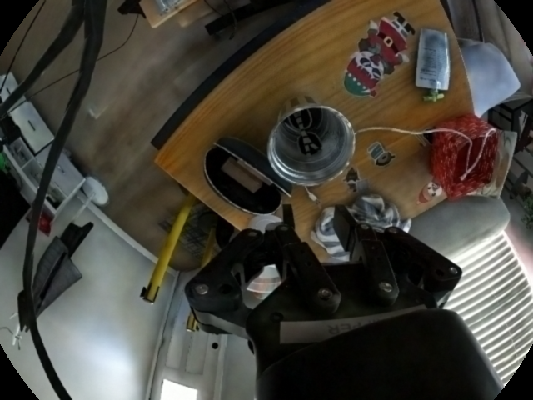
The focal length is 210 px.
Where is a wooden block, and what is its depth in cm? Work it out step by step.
Location: (236, 173)
Edge pixels: (224, 162), (259, 188)
Size in the image = √((259 − 224)² + (188 − 162)²) = 44 px
Actual size ≈ 7.6 cm
Depth = focal length × actual size / size in the image = 210 × 7.6 / 44 = 36.3 cm
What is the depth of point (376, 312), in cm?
6.2
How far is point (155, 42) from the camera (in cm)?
87.5
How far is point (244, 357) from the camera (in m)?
1.295
